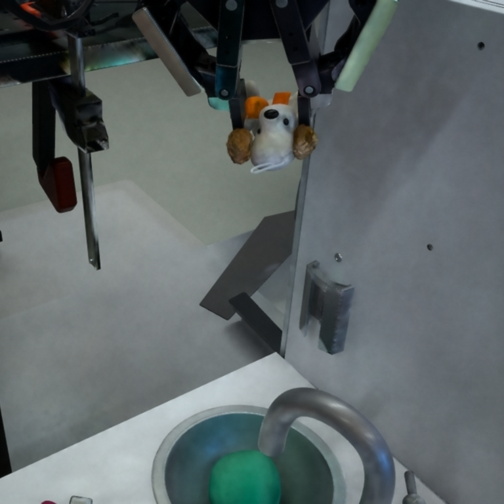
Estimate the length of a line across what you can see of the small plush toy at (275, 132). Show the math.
Physical size ≈ 4.6 cm
Edges: (244, 122), (316, 146)
Size in pixels = √((316 - 244)² + (146 - 122)²) = 76 px
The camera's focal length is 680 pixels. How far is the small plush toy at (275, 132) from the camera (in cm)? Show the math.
Distance = focal length × physical size / size in pixels = 680 × 4.6 / 76 = 41.2 cm
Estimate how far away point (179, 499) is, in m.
0.61
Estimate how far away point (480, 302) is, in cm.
47.7
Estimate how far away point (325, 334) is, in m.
0.61
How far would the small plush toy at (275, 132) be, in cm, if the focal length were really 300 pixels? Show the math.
Distance = focal length × physical size / size in pixels = 300 × 4.6 / 76 = 18.2 cm
